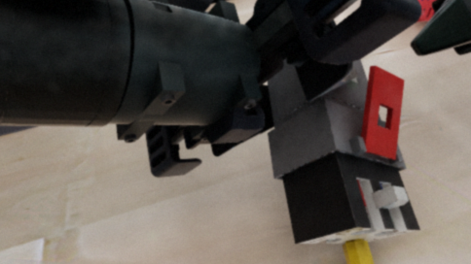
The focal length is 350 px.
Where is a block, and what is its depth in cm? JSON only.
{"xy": [335, 198], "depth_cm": 17.0}
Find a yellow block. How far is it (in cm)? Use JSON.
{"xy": [361, 255], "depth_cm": 18.8}
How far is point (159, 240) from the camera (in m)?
0.25
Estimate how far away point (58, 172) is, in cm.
31.0
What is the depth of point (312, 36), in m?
0.13
